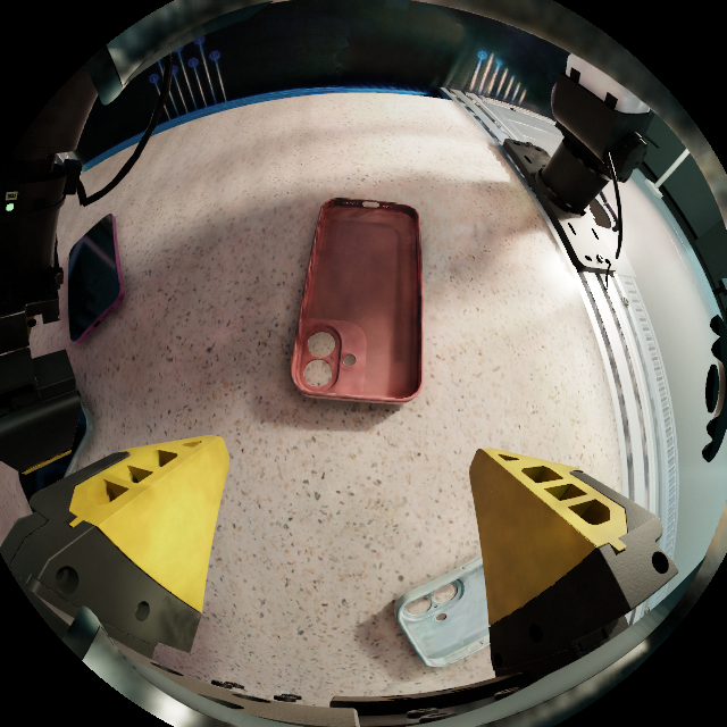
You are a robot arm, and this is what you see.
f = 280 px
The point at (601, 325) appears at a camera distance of nineteen centimetres.
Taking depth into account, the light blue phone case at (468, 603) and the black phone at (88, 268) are forty-one centimetres apart.
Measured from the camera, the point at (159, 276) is eighteen centimetres away.
